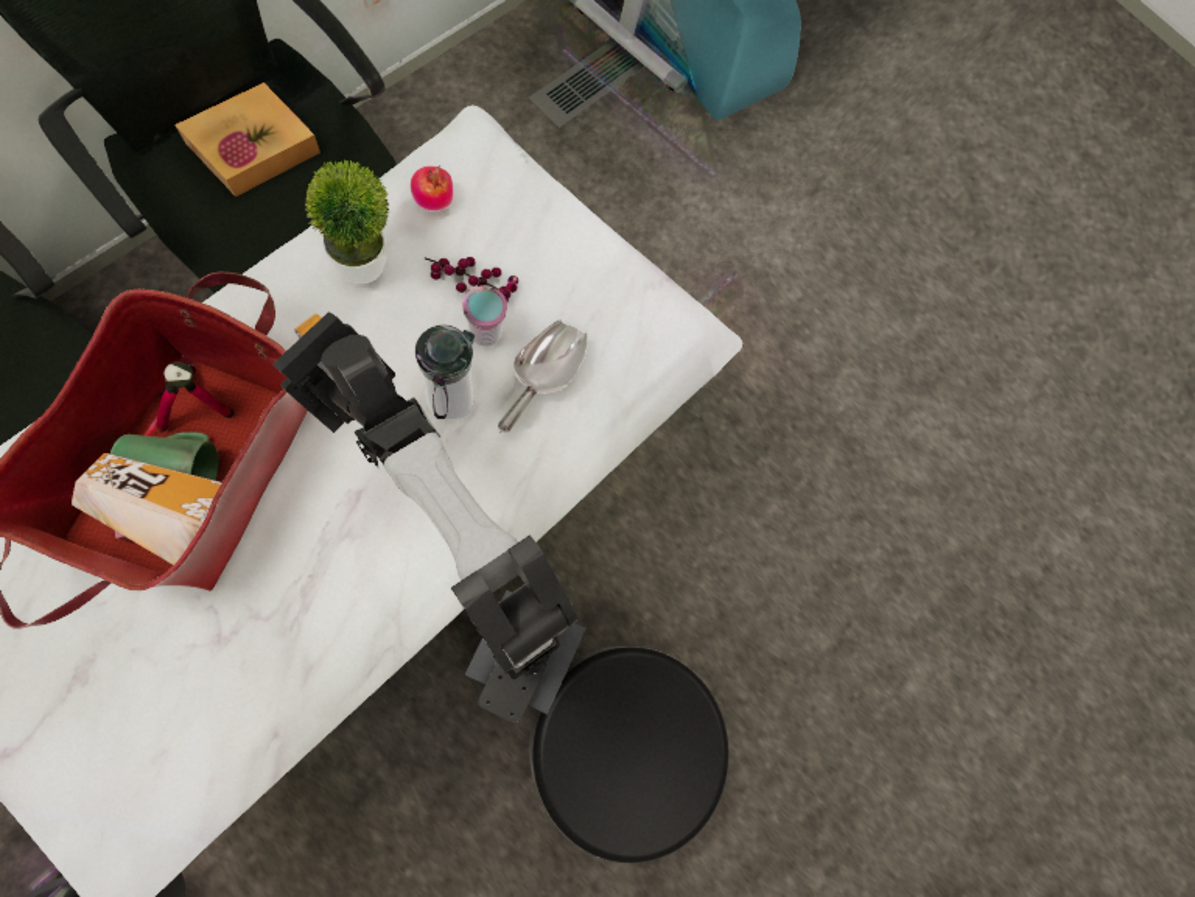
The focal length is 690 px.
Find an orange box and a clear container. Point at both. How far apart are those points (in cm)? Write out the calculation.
Orange box: pixel (246, 144), depth: about 148.2 cm
Clear container: pixel (433, 348), depth: about 96.2 cm
Offset in the image plane: about 73.2 cm
Depth offset = 148.2 - 96.2 = 52.0 cm
Distance = sqrt(offset in the image plane^2 + depth offset^2) = sqrt(73.2^2 + 52.0^2) = 89.8 cm
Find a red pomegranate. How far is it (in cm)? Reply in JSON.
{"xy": [428, 179], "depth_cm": 118.6}
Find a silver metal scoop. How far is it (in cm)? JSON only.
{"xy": [557, 358], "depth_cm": 120.5}
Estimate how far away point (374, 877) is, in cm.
157.8
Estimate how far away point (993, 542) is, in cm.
204.7
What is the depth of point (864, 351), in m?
2.157
